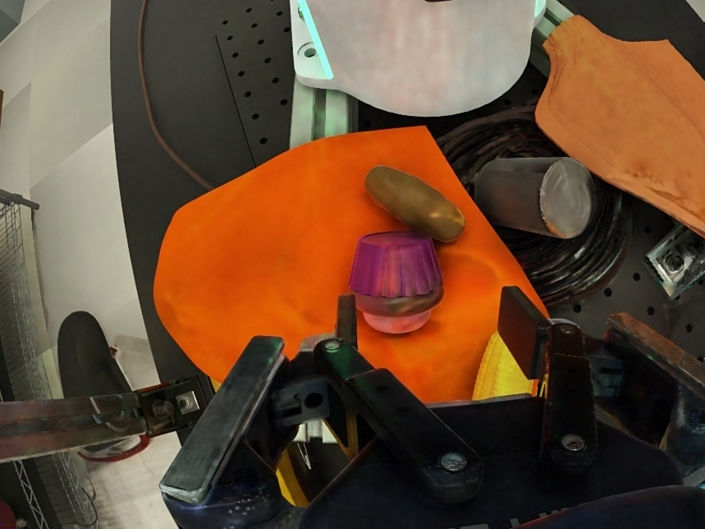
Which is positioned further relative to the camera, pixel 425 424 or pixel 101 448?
pixel 101 448

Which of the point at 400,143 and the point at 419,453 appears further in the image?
the point at 400,143

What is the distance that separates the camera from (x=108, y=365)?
1.054 m

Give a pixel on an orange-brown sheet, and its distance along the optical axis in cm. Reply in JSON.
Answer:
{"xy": [611, 106], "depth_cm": 21.4}

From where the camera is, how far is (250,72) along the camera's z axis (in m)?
0.324

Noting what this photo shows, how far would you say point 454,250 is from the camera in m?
0.224

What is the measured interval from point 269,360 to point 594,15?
0.394 m

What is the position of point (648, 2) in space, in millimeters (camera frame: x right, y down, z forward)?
(288, -259, 282)

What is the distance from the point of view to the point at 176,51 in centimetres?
36.7

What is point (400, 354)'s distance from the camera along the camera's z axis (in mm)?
213

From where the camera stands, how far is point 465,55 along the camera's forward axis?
0.198 metres

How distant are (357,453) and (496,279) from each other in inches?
5.47

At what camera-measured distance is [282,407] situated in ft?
0.372

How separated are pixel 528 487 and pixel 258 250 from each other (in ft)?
0.627

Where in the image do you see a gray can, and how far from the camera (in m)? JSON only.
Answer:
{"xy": [537, 186], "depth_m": 0.191}

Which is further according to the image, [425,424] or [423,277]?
[423,277]

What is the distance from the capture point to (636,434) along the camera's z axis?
0.331 feet

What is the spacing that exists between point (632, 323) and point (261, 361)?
0.369 feet

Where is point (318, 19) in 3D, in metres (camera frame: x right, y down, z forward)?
(-0.019, -0.131, 0.198)
